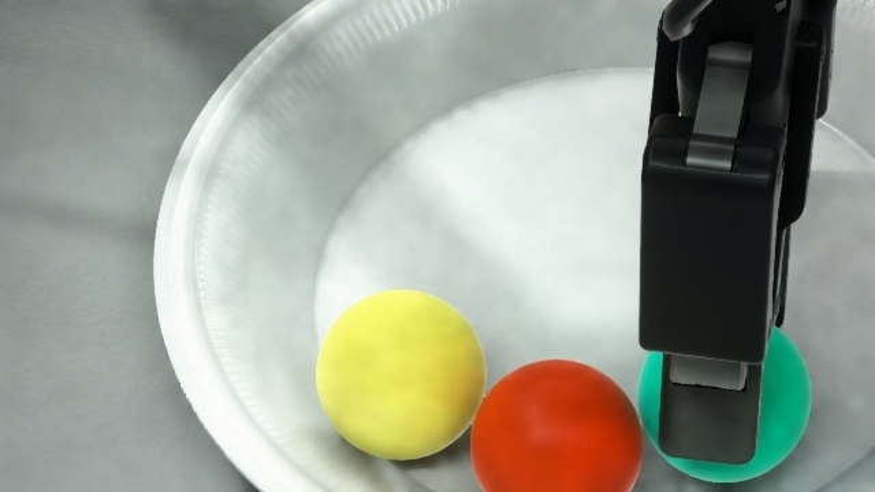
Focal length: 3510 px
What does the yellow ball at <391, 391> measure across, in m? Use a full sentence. In reality, the yellow ball at <391, 391> is 0.04 metres wide.
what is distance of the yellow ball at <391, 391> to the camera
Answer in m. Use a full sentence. From the lens, the yellow ball at <391, 391> is about 0.80 metres away.
